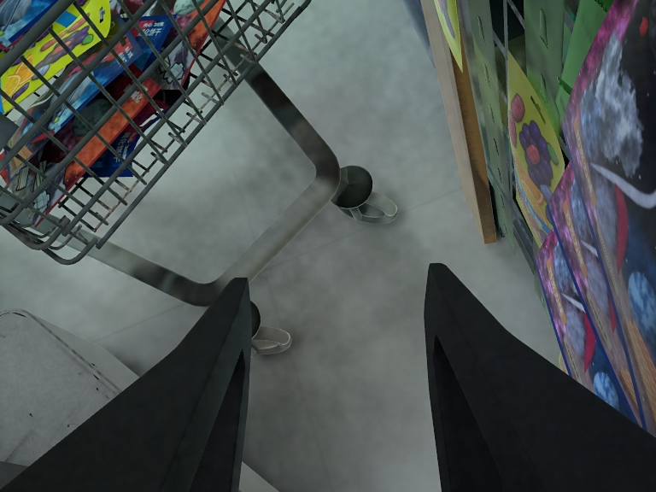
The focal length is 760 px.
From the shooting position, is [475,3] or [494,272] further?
[494,272]

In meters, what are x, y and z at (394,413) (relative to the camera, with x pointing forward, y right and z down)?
(1.032, 0.090, 0.229)

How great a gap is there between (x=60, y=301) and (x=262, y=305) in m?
0.356

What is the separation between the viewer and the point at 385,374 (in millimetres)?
1056

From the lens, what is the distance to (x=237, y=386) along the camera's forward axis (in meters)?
0.143

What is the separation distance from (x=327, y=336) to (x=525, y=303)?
284mm

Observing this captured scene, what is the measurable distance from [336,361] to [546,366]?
0.987m

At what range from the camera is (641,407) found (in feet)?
0.833

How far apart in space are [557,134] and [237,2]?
1023 millimetres

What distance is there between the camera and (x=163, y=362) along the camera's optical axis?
0.375 feet

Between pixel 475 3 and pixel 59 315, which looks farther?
pixel 59 315

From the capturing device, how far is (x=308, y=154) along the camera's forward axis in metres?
0.976

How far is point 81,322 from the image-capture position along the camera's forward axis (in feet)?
3.997

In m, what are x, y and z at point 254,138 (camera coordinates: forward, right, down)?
(1.267, -0.124, -0.180)

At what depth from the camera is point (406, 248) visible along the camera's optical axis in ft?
3.675

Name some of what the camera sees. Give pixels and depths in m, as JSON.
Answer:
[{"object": "hanging yellow packet", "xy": [528, 145], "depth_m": 0.552}, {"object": "grey wire shopping cart", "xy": [331, 183], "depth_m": 0.955}]

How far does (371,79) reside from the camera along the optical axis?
125.2 centimetres

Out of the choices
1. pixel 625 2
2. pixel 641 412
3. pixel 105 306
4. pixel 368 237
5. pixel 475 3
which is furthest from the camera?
pixel 105 306
